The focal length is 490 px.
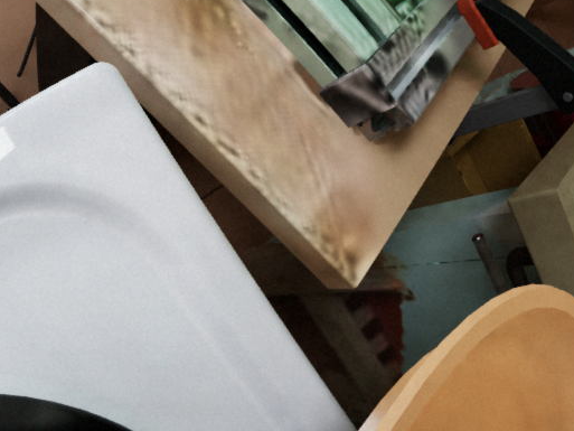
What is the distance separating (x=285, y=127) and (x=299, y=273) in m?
0.605

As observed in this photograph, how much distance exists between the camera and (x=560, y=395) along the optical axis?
178 millimetres

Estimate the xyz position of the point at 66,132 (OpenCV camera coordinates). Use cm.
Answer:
(-7.1, -2.8, 14.7)

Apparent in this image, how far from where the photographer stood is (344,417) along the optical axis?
0.182 m

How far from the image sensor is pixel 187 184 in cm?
16.6

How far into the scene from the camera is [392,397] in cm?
11.6

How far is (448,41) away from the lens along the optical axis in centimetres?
25.2

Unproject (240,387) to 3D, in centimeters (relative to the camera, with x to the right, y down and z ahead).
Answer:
(-1.7, 6.2, 17.0)

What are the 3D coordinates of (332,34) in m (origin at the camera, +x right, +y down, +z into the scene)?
(0.020, -0.084, 0.217)

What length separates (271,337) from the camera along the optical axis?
172mm

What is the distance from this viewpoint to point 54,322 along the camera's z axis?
0.142 m

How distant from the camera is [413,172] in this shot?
0.901 feet

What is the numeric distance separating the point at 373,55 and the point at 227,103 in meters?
0.071

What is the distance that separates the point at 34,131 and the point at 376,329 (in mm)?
671

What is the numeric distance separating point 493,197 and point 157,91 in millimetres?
389

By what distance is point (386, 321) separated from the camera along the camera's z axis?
705mm

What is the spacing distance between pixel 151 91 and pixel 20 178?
0.088 metres
